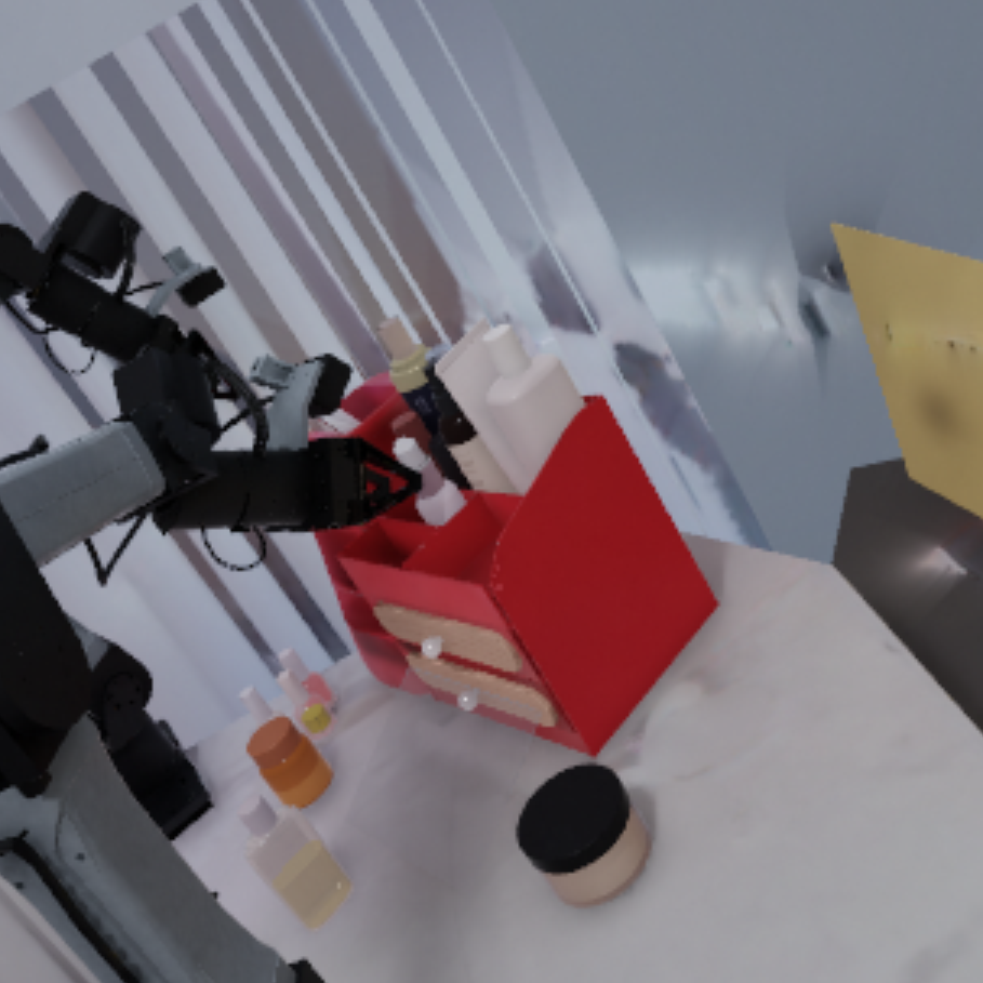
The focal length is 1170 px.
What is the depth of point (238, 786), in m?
1.117
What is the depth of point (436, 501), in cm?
96.4
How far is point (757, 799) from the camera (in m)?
0.785
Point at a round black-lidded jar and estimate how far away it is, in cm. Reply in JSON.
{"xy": [592, 884], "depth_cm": 76.4}
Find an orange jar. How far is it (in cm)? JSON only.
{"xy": [313, 776], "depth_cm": 102.7}
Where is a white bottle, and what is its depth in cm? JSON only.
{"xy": [540, 413], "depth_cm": 88.2}
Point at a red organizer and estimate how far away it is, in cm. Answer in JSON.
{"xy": [536, 624], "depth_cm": 87.0}
